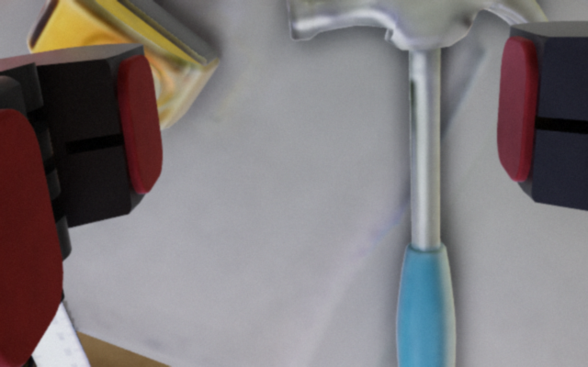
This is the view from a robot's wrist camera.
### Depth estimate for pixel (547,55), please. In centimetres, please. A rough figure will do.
12 centimetres

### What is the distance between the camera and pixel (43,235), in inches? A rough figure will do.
4 inches

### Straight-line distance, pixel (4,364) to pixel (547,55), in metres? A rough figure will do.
0.12 metres

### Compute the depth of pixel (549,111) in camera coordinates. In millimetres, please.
125 millimetres

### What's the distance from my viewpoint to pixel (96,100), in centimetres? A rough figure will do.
13 centimetres

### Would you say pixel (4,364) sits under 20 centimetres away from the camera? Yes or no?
yes

